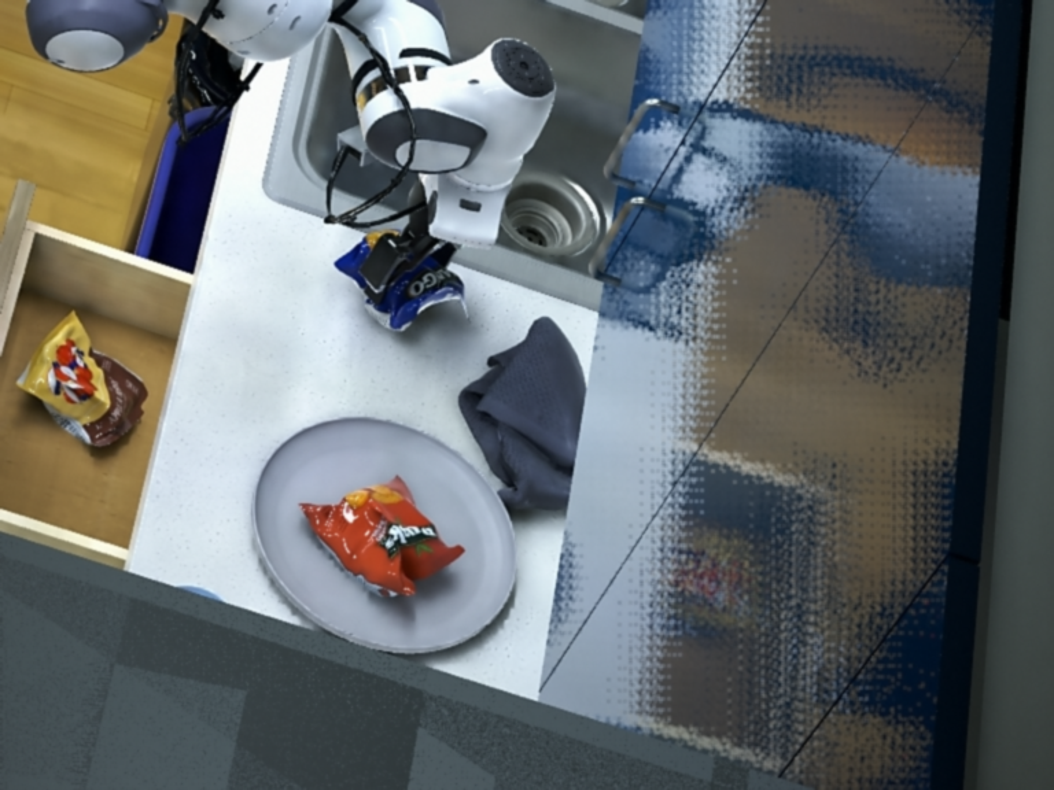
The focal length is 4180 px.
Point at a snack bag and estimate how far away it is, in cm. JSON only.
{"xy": [83, 381], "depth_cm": 413.6}
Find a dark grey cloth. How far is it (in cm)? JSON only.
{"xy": [511, 434], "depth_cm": 409.2}
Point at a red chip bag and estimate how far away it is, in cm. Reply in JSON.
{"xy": [361, 523], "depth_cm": 394.1}
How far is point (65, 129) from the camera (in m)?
5.306
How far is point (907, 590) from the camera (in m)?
2.376
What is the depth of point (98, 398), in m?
4.119
